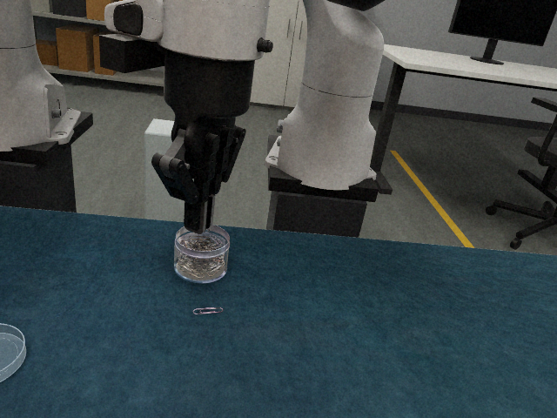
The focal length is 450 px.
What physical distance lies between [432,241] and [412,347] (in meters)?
1.851

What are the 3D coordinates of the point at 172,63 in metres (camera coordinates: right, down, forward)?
(-0.084, -0.116, 0.355)

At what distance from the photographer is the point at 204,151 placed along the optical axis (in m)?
0.395

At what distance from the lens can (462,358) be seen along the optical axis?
0.419 meters

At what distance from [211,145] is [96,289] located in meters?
0.184

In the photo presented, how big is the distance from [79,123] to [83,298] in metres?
0.450

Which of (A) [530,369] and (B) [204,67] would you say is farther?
(A) [530,369]

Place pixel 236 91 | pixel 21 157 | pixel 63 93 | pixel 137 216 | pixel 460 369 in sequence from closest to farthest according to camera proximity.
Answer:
pixel 236 91
pixel 460 369
pixel 21 157
pixel 63 93
pixel 137 216

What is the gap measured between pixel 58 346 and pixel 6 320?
0.058 meters

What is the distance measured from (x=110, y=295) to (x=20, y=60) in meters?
0.402

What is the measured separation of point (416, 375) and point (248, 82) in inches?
11.52

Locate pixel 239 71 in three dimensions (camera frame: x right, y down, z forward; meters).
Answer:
(-0.031, -0.110, 0.359)

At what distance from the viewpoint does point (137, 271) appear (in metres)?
0.467

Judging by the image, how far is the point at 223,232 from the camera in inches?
19.27

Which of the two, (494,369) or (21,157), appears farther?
(21,157)

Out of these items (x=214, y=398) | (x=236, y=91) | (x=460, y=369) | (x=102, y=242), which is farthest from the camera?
(x=102, y=242)

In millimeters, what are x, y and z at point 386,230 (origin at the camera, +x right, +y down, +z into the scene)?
(535, 105, 2203)

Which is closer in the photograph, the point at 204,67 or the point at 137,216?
the point at 204,67

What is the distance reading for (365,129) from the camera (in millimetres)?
682

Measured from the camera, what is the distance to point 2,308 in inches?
15.55

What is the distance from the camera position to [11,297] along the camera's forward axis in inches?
16.10

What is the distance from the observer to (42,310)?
1.311ft

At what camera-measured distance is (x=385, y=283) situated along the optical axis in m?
0.510
